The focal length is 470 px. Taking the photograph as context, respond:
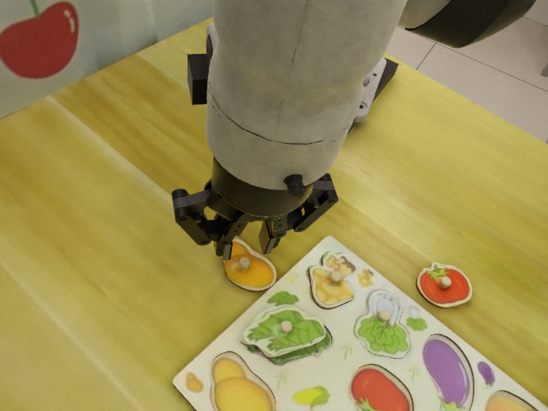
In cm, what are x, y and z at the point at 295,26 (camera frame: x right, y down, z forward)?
(0.9, -7.1, 18.4)

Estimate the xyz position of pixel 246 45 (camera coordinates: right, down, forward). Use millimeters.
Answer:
(-12, -69, 202)

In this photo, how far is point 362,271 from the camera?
0.488 metres

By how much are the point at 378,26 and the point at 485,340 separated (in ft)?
1.262

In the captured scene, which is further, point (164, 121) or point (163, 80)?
point (163, 80)

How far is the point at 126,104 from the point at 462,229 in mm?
446

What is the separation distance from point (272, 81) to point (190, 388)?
0.287m

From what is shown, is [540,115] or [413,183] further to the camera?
[540,115]

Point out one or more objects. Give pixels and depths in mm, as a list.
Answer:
- white vegetable puzzle board (342,378): 416 mm

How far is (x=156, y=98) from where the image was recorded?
616mm

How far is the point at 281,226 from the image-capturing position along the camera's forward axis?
0.390 metres

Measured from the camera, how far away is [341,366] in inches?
16.64

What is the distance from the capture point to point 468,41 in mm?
272

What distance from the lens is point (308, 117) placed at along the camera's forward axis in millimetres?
233

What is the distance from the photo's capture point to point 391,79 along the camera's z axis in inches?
28.10

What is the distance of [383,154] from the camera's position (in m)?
0.610

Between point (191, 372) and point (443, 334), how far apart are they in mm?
243

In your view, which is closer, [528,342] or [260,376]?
[260,376]
